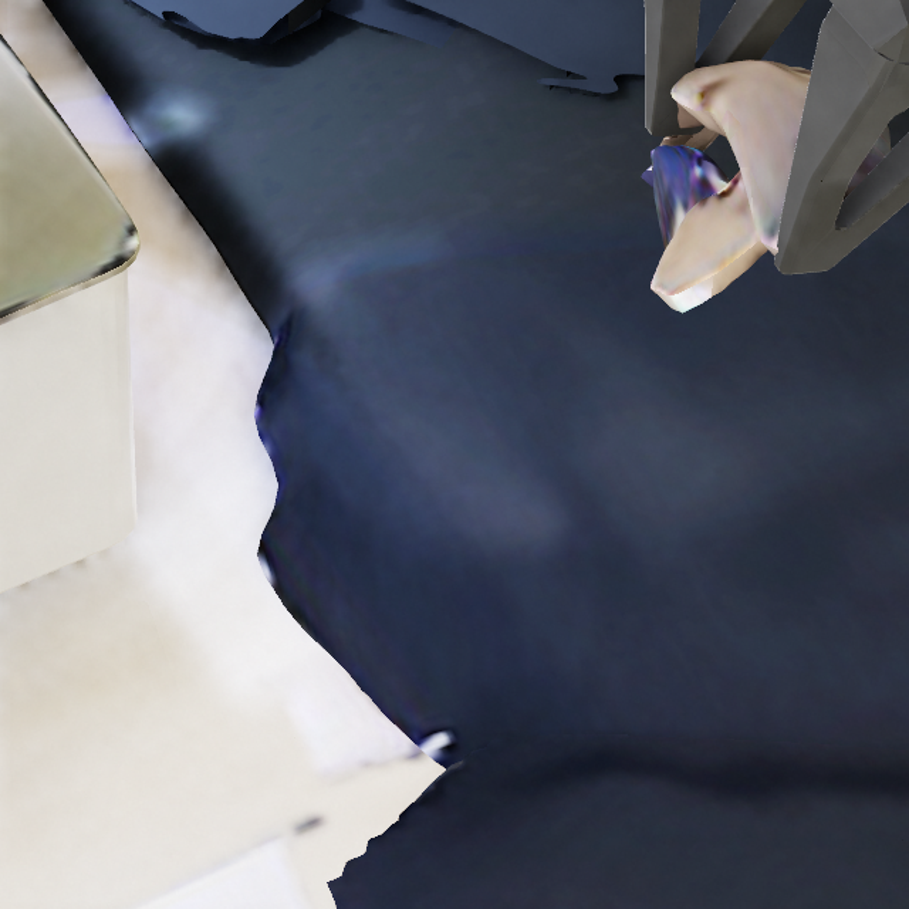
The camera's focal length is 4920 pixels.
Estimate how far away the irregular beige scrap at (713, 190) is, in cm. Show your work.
Physical span ≈ 5.4 cm
Endpoints: (692, 308), (738, 61)
Apparent span = sqrt((738 - 692)^2 + (308 - 61)^2) = 251 px
Depth = focal length * physical span / apparent span = 4920 * 5.4 / 251 = 105.8 cm
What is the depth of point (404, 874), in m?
1.071
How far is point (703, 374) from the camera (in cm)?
113.1
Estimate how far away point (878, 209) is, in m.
1.034
